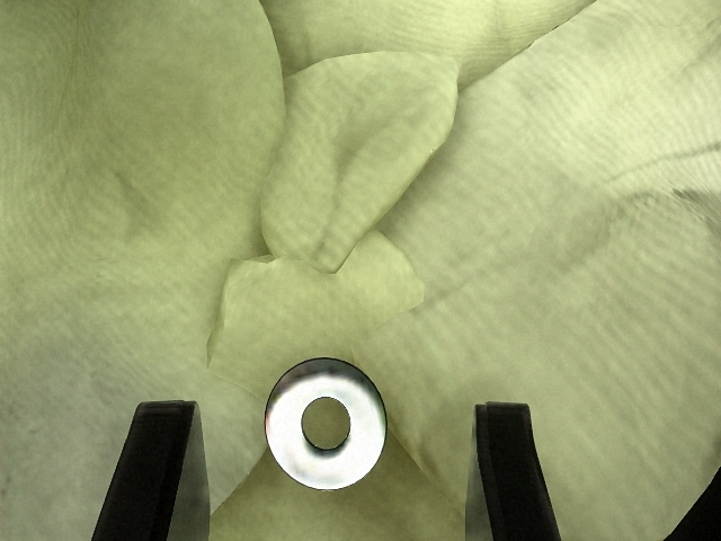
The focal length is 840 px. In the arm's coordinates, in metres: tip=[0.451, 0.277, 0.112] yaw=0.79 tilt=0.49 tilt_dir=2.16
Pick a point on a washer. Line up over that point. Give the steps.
Washer: pixel (330, 377)
Going straight down, the gripper lands at: (316, 411)
Gap right in the picture ≈ 0.001 m
Gap up in the picture ≈ 0.008 m
Picture right, in the arm's axes = (cos(yaw), sin(yaw)) = (cos(0.79), sin(0.79)) = (0.704, 0.710)
Picture up, in the arm's axes = (-sin(yaw), cos(yaw)) = (-0.710, 0.704)
Move = gap right × picture right + gap up × picture up = 0.001 × (0.704, 0.710) + 0.008 × (-0.710, 0.704) = (-0.005, 0.006) m
Goal = tip + move = (0.451, 0.277) + (-0.005, 0.006) = (0.446, 0.283) m
Length of the move = √((-0.005)² + 0.006²) = 0.008 m
Lined up before the move (within 0.02 m)? 0.008 < 0.02, so yes
